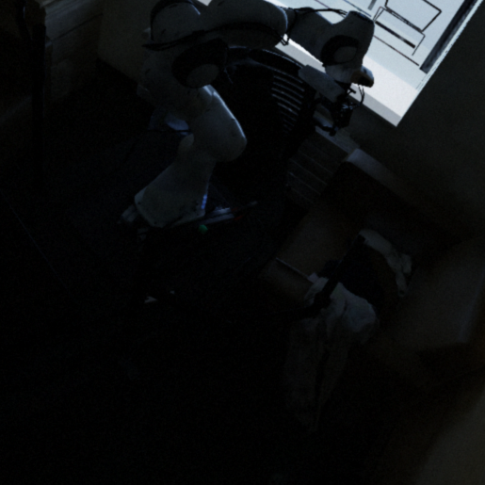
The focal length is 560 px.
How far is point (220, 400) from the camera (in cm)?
216.8
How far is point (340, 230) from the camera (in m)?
2.21
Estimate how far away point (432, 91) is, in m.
2.02
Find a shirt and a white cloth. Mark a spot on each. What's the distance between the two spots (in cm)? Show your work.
Shirt: at (320, 359), depth ~ 174.4 cm
White cloth: at (399, 259), depth ~ 222.3 cm
Difference across the image ~ 49.0 cm
Depth difference = 222.3 - 174.4 = 47.9 cm
Total distance = sqrt(difference across the image**2 + depth difference**2) = sqrt(49.0**2 + 47.9**2) = 68.5 cm
